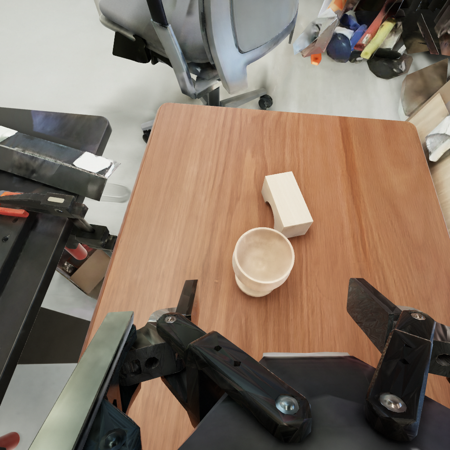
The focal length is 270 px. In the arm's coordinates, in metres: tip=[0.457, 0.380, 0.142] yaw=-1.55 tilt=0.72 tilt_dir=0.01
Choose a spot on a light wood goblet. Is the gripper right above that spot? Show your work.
Light wood goblet: at (262, 245)
Where the gripper would land: (254, 309)
Error right in the picture ≈ 0.005 m
Error up in the picture ≈ 0.046 m
Picture right, in the arm's axes = (cos(yaw), sin(yaw)) = (cos(-1.55), sin(-1.55)) = (0.021, -1.000)
Picture up, in the arm's axes = (-sin(yaw), cos(yaw)) = (1.000, 0.021)
Move = error right × picture right + error up × picture up = 0.005 × (0.021, -1.000) + 0.046 × (1.000, 0.021) = (0.046, -0.004) m
Target = tip + move = (0.457, 0.380) + (0.046, -0.004) = (0.503, 0.376) m
Distance to move = √(0.046² + (-0.004)²) = 0.046 m
Lined up (within 0.02 m)? 0.046 ≥ 0.02, so no
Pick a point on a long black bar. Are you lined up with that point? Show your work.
Long black bar: at (56, 160)
Where the gripper would land: (254, 309)
Error right in the picture ≈ -0.245 m
Error up in the picture ≈ 0.197 m
Picture right, in the arm's axes = (cos(yaw), sin(yaw)) = (cos(-1.55), sin(-1.55)) = (0.021, -1.000)
Picture up, in the arm's axes = (-sin(yaw), cos(yaw)) = (1.000, 0.021)
Move = error right × picture right + error up × picture up = -0.245 × (0.021, -1.000) + 0.197 × (1.000, 0.021) = (0.192, 0.249) m
Target = tip + move = (0.457, 0.380) + (0.192, 0.249) = (0.649, 0.629) m
Distance to move = √(0.192² + 0.249²) = 0.314 m
Lined up (within 0.02 m)? 0.314 ≥ 0.02, so no
